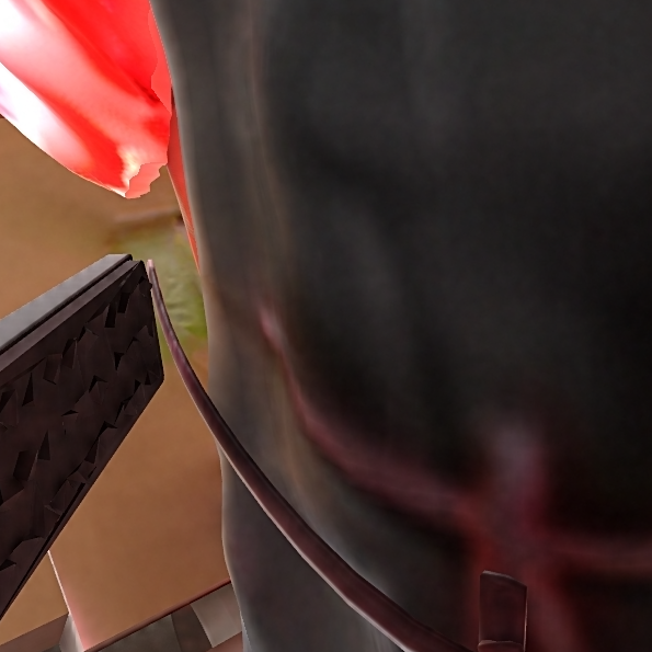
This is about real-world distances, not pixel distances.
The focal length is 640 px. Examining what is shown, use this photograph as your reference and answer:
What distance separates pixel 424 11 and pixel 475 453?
0.188 feet

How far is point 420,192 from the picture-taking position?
86 millimetres

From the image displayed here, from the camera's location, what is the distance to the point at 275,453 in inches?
5.44

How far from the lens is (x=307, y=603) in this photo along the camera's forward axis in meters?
0.138

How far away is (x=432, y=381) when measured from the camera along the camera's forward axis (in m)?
0.088

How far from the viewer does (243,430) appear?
15.0 cm

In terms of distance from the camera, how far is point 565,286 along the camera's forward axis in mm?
73

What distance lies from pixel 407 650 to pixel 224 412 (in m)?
0.096

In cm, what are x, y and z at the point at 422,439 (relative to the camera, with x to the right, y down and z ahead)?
(1.3, 1.6, 8.7)

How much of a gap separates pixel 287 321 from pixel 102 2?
9.02 inches

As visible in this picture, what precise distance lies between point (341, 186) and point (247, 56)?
37 millimetres

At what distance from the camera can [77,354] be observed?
7.4cm

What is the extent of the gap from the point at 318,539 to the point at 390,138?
0.170 feet

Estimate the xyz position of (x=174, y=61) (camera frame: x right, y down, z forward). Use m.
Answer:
(-0.034, -0.061, 0.152)

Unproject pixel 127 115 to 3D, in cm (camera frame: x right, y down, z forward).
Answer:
(-10.2, -10.9, 34.7)

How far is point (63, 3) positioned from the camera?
11.13 inches

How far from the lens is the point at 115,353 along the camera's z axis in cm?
8.4
